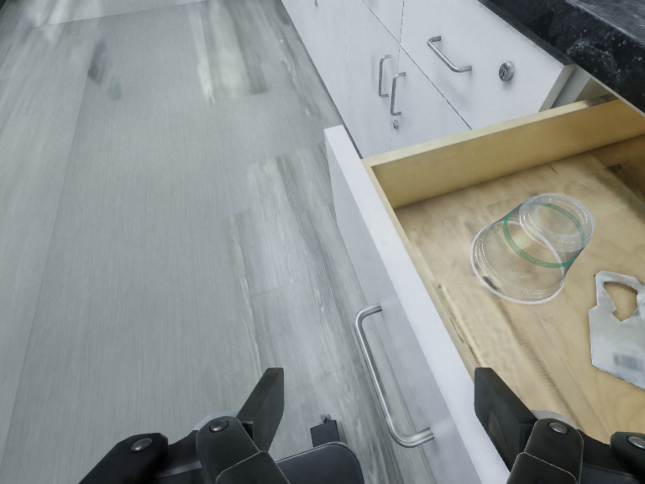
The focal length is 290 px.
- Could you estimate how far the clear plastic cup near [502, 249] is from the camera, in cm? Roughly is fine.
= 25
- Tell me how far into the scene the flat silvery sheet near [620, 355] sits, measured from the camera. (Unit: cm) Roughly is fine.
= 22
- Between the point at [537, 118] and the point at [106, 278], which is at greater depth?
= point at [106, 278]
